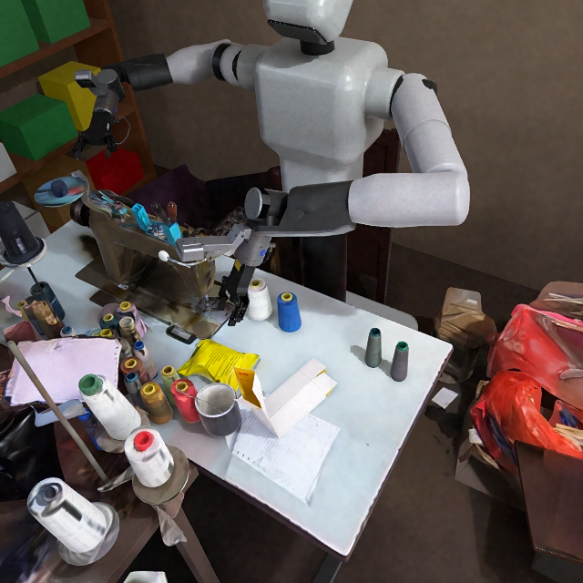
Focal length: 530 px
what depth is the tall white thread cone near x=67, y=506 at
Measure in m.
0.78 m
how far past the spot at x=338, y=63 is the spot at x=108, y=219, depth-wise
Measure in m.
0.22 m
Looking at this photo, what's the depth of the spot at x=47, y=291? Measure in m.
1.28 m
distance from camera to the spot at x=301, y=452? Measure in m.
1.06 m
